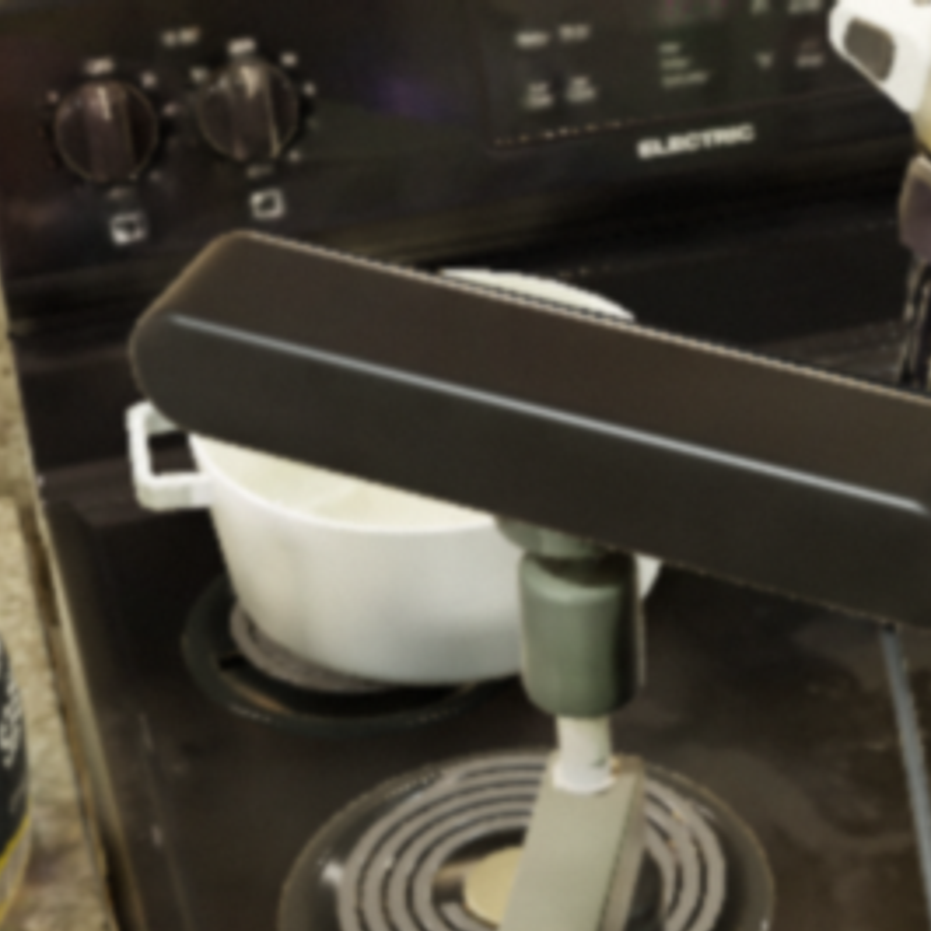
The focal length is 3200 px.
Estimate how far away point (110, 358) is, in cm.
172.1
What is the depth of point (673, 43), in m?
1.711
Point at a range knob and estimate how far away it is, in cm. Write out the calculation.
Position in the image: (92, 113)
Edges: (56, 131), (157, 131)
Size in the image = 157 - 56 = 101 px
Physical size: about 5.1 cm
Distance = focal length * physical size / size in the image = 3200 * 5.1 / 101 = 161.6 cm
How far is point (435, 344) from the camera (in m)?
0.598
